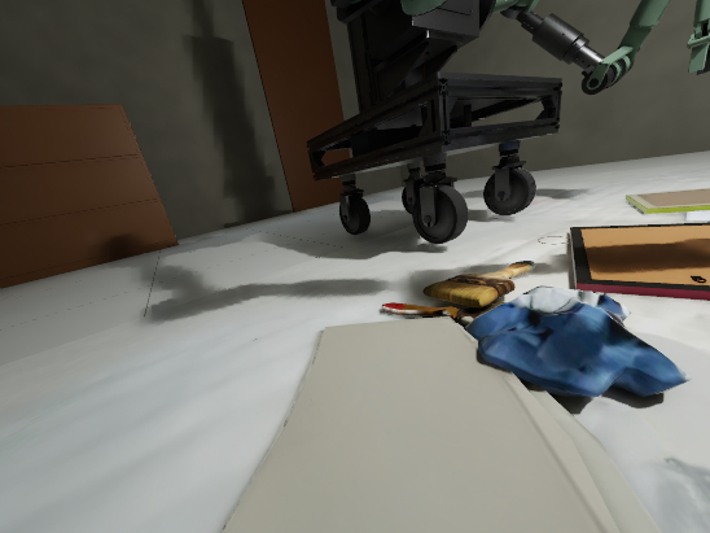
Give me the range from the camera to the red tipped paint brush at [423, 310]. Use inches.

16.3

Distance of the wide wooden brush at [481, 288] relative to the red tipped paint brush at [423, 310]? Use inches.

3.6

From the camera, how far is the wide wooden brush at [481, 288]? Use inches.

15.9

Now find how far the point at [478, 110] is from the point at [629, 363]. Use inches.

37.8

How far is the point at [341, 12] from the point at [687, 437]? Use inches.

36.6

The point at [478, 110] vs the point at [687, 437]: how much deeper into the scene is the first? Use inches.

29.5

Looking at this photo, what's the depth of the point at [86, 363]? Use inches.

17.8

